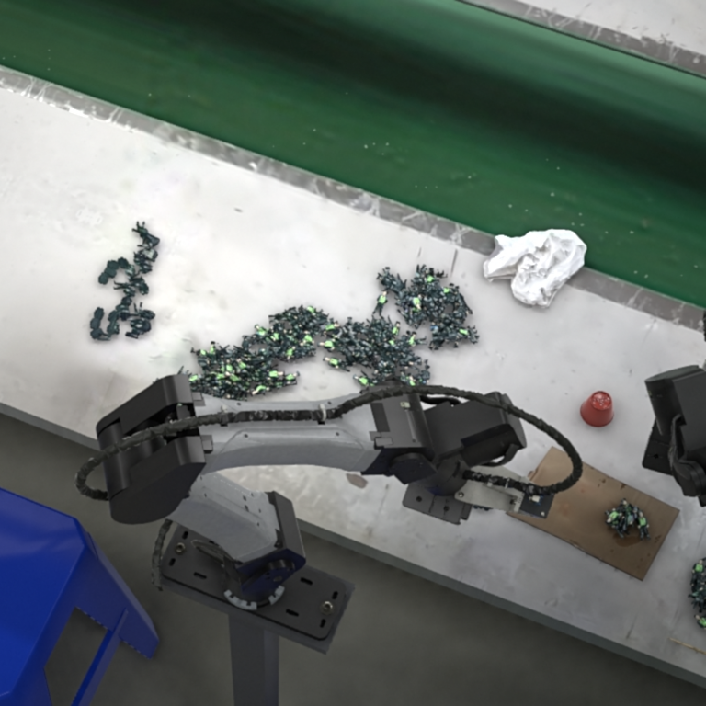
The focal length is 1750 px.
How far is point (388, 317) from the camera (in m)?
2.086
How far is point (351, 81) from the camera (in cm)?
226.9
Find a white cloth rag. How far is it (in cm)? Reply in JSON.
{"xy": [540, 271], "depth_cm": 209.4}
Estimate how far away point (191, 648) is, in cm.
266.1
